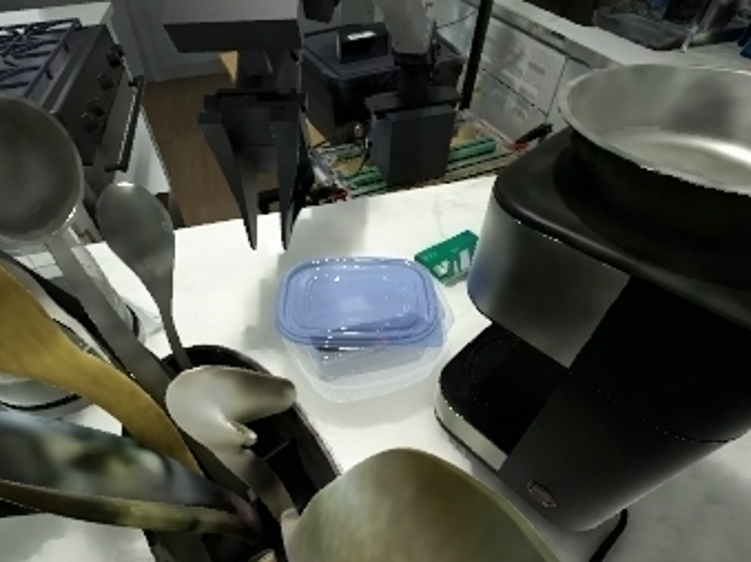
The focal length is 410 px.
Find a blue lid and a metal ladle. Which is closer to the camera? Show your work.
Blue lid: pixel (357, 302), depth: about 41.0 cm
Metal ladle: pixel (27, 167), depth: about 23.1 cm
Compare the depths: 23.1 < 41.0
Closer: metal ladle
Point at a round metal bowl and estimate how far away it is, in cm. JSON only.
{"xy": [639, 129], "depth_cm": 24.3}
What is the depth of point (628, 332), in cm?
19.5
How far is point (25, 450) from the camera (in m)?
0.198
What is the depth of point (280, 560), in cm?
32.1
